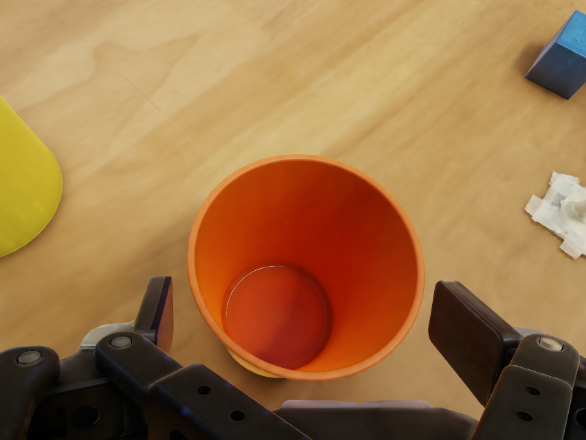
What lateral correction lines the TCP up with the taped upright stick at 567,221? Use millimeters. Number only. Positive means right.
+160
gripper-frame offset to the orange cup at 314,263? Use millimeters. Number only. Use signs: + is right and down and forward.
[+17, +15, +56]
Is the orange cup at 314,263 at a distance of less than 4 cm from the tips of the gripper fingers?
No
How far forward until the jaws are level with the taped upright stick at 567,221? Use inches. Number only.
3.4
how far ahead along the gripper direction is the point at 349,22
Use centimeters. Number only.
18.5
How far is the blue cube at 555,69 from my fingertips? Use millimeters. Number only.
237
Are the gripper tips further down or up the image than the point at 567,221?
Down
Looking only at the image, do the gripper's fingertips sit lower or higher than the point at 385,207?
Lower
